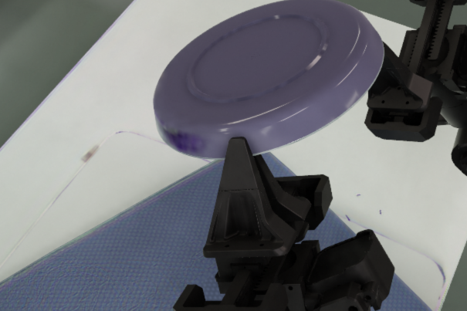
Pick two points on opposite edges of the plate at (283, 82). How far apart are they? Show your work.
Real span: about 17.1 cm
Edges: (158, 132), (372, 25)
Apparent span = sqrt((372 - 158)^2 + (132 - 25)^2) = 239 px
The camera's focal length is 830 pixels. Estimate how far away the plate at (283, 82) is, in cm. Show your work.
Depth = focal length * real span / apparent span = 830 * 17.1 / 239 = 59.4 cm
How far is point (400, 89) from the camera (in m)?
0.74
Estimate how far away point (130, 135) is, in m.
1.13
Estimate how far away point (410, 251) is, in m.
1.01
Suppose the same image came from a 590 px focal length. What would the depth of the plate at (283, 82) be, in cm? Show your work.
Depth = focal length * real span / apparent span = 590 * 17.1 / 239 = 42.2 cm
